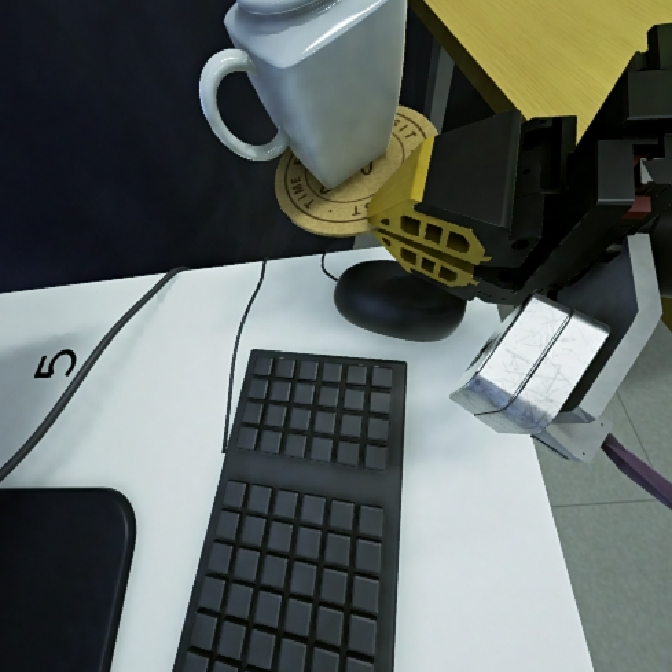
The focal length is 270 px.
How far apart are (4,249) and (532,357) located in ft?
1.881

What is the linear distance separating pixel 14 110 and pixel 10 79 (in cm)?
3.0

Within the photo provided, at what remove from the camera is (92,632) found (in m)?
0.179

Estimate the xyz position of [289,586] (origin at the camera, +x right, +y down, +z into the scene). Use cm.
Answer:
(-3.0, 16.1, 16.8)

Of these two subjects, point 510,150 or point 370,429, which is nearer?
point 510,150

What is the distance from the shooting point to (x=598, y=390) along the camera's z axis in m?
0.074

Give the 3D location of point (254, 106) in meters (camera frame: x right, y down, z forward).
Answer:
(-0.181, -0.512, 0.610)

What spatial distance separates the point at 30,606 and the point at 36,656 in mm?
30

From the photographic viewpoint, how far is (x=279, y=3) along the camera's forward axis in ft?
0.302

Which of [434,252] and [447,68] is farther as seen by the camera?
[447,68]

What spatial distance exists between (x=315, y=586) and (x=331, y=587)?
0.011 meters

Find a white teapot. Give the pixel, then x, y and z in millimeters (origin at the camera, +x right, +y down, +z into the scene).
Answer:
(329, 44), at (-2, -102, 96)

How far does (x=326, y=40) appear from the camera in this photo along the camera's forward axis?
0.313 ft

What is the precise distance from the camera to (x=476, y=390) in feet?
0.276

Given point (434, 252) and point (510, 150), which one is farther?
point (434, 252)

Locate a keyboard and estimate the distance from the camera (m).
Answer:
[309,443], 0.198 m

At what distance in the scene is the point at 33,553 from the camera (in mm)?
204

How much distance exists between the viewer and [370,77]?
113 millimetres

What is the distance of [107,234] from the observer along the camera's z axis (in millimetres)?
437
